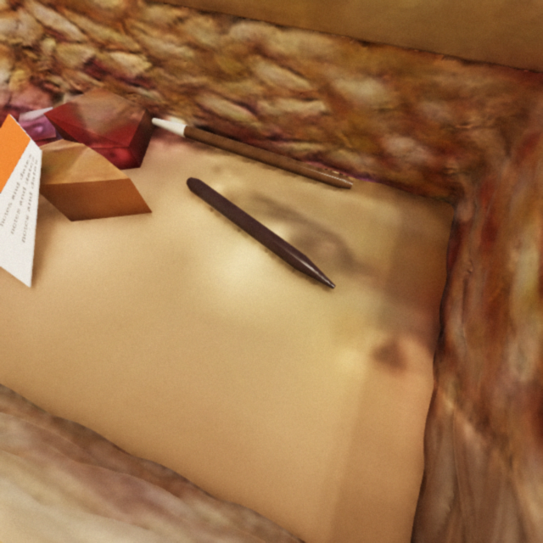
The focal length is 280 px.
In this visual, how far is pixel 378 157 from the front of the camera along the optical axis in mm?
152

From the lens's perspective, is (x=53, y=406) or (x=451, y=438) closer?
(x=451, y=438)

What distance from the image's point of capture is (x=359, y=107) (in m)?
0.134

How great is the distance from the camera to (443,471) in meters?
0.093

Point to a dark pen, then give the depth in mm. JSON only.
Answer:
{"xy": [268, 243], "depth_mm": 140}

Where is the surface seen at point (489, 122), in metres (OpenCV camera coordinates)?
(0.092, -0.063, 0.120)

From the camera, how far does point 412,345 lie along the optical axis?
4.91 inches

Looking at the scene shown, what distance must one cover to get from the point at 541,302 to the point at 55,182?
0.192 metres

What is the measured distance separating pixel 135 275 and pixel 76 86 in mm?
148

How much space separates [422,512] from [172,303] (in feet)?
0.413

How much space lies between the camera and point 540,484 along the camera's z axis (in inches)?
2.41

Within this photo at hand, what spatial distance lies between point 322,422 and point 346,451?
0.013 metres

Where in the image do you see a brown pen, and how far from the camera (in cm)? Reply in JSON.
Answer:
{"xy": [251, 151], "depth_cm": 16.9}

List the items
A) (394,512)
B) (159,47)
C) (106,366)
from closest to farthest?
(394,512) → (106,366) → (159,47)

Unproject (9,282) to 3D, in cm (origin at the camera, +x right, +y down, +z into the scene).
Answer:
(-13.1, 0.6, 14.1)

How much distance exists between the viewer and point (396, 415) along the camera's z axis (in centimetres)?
11.3

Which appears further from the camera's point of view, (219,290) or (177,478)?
(219,290)

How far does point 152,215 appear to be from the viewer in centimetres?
15.8

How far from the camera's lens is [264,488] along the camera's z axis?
0.103 m
